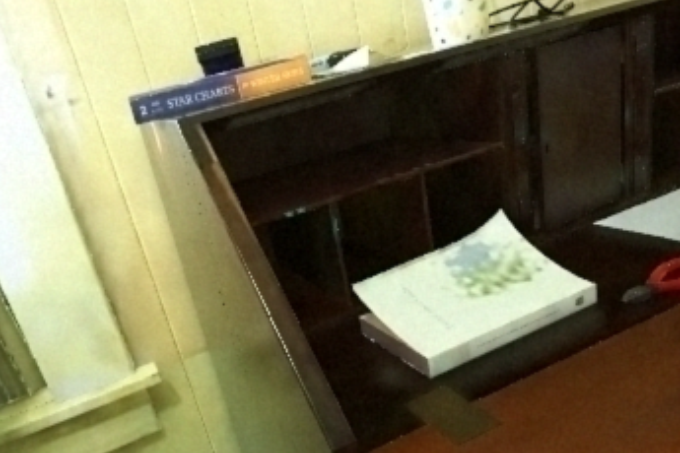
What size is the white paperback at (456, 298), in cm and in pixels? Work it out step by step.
True size: about 20.4 cm
Edge pixels: (370, 339), (545, 257)
Size in pixels = sqrt((545 - 370)^2 + (339 - 257)^2) = 193 px
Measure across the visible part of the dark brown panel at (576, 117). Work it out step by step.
True size: about 22.4 cm
Edge pixels: (576, 35), (576, 218)
Size in pixels = 218 - 35 = 183 px
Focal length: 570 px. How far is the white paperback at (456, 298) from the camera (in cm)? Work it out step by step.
Distance from the camera = focal length * true size / size in pixels = 570 * 20.4 / 193 = 60.2 cm
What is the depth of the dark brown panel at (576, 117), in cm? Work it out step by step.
Distance from the camera = focal length * true size / size in pixels = 570 * 22.4 / 183 = 69.8 cm
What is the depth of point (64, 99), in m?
0.755
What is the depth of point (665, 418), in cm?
39.8
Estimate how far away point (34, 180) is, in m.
0.751
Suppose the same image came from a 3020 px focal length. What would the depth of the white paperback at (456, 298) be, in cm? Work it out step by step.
Distance from the camera = focal length * true size / size in pixels = 3020 * 20.4 / 193 = 319.2 cm
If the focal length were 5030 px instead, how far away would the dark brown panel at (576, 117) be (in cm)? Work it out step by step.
Distance from the camera = focal length * true size / size in pixels = 5030 * 22.4 / 183 = 615.7 cm
